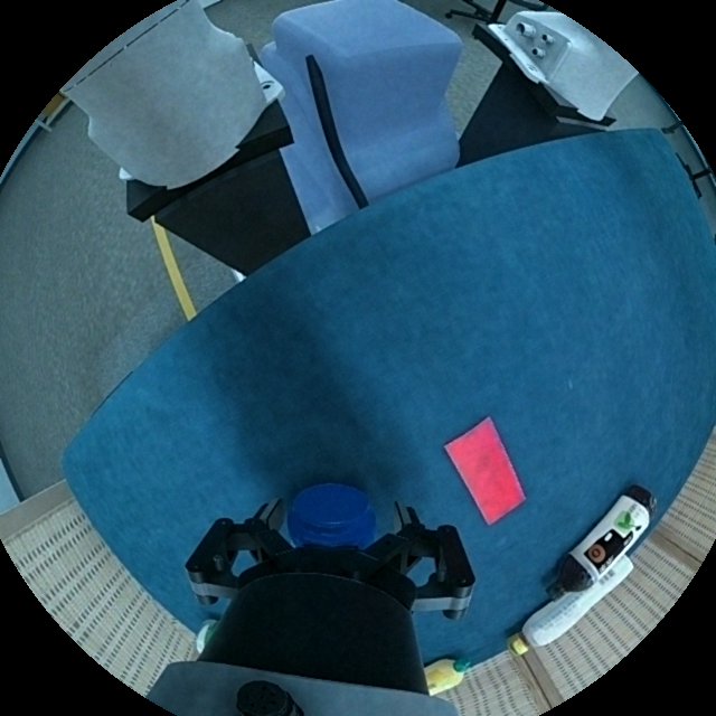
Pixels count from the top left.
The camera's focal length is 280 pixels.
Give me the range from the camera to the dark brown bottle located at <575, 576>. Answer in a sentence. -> From the lens, the dark brown bottle located at <575, 576> is about 18.7 cm away.
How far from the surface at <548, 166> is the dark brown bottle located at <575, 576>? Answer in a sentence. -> The actual distance between the dark brown bottle located at <575, 576> and the surface at <548, 166> is close to 48.6 cm.
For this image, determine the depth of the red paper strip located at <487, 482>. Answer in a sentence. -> Seen from the camera, the red paper strip located at <487, 482> lies at a depth of 21.4 cm.
